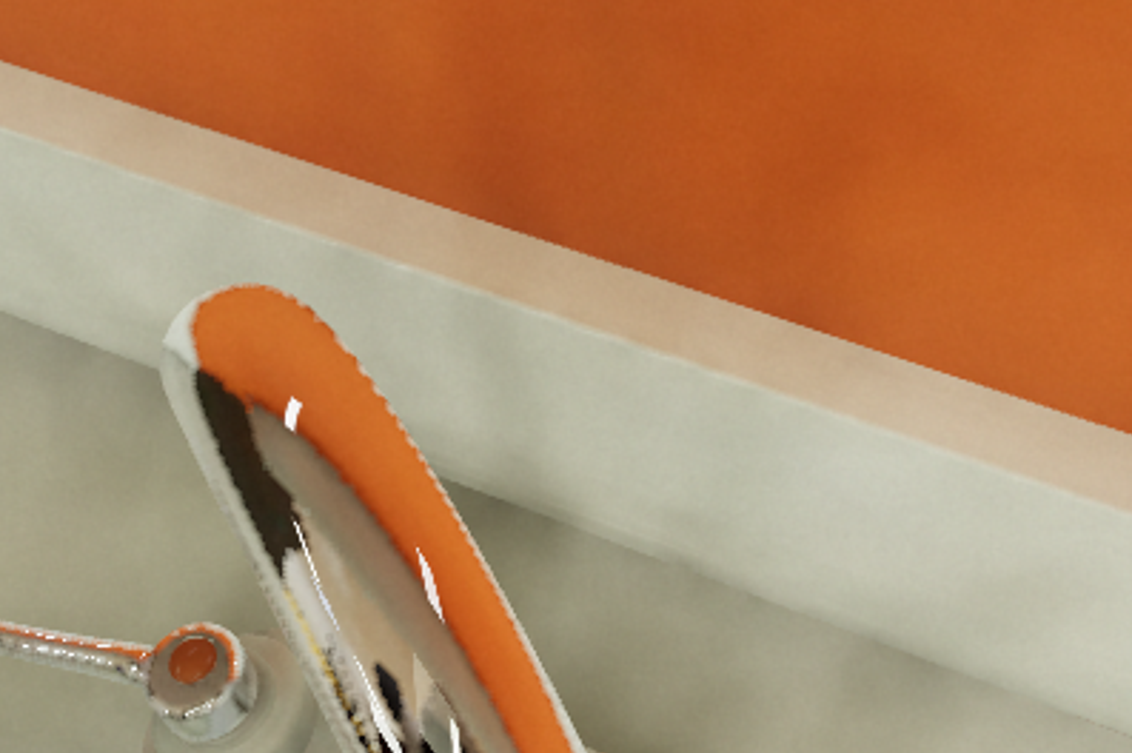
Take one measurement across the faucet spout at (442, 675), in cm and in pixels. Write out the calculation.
Physical size ≈ 1.7 cm
Opposite edges: (333, 733), (524, 632)
Size in pixels = √((524 - 333)² + (733 - 632)²) = 216 px
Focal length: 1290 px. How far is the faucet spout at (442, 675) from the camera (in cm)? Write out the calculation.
Depth = focal length · physical size / size in pixels = 1290 · 1.7 / 216 = 10.2 cm
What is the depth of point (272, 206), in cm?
30.9
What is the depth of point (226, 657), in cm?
28.0
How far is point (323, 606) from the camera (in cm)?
10.6
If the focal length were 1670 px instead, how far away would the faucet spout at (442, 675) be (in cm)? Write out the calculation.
Depth = focal length · physical size / size in pixels = 1670 · 1.7 / 216 = 13.1 cm
